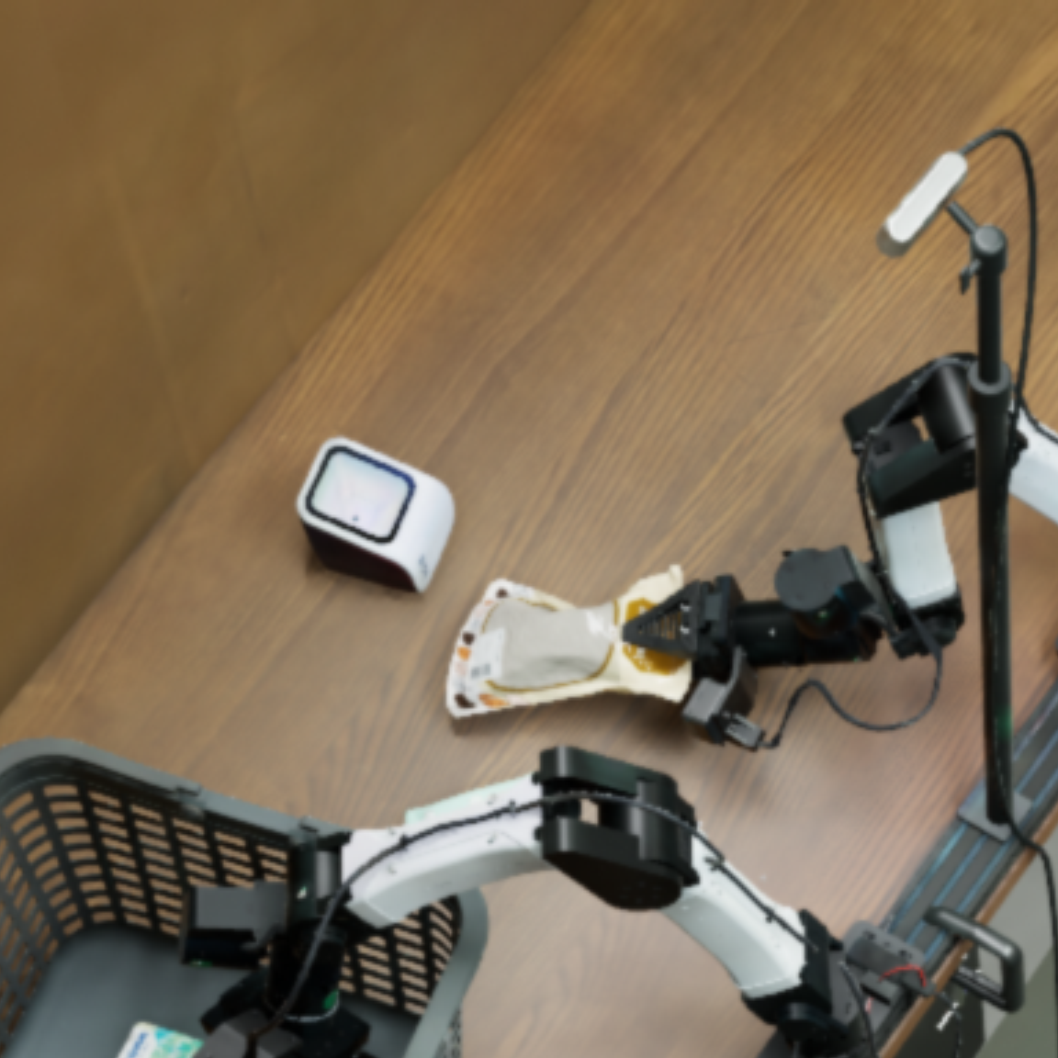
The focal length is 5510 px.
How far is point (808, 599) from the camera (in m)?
4.500
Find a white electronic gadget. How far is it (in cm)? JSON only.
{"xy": [351, 494], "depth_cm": 471.7}
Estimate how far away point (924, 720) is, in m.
4.685
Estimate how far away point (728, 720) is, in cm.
456.7
